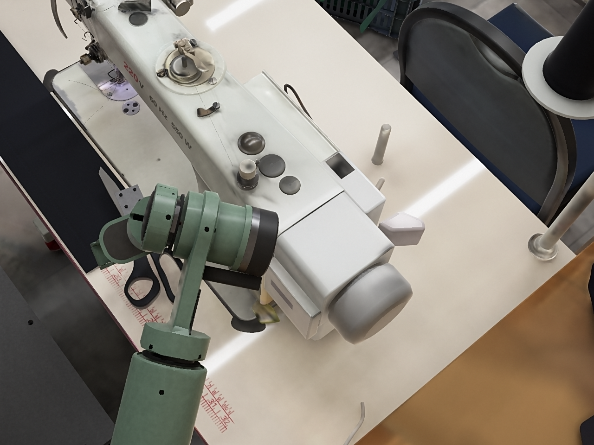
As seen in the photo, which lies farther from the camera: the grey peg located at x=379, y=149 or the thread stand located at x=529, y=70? The grey peg is more distant.
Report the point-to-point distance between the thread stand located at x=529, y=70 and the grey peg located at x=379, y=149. About 32.3 cm.
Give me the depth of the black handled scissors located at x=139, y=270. About 92.7 cm.
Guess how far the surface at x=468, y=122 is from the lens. Looks like 132.9 cm.
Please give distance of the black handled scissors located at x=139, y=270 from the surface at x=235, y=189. Approximately 20.0 cm.
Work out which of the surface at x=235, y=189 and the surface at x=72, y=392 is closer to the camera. The surface at x=235, y=189, by the look of it.
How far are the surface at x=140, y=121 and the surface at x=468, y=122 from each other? 57.7 cm or so.
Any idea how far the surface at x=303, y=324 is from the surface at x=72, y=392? roughly 67.6 cm
